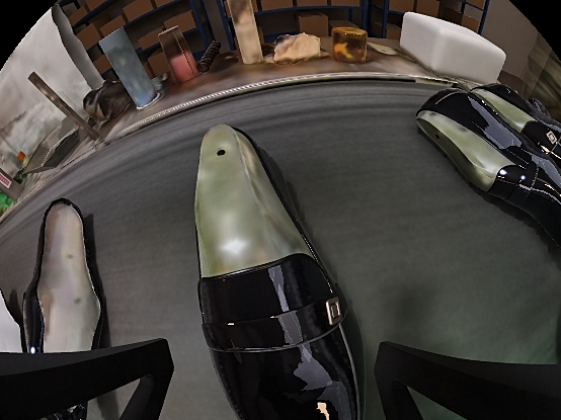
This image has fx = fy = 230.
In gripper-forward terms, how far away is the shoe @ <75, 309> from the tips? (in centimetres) 7.4 centimeters
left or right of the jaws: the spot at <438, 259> right
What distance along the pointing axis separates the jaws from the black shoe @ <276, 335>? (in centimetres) 2.8 centimeters
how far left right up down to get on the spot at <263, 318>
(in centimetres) 0.5 centimeters left / 0.3 centimeters up
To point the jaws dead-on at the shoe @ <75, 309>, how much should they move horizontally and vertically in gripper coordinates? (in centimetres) 19.6 centimeters left / 3.5 centimeters down
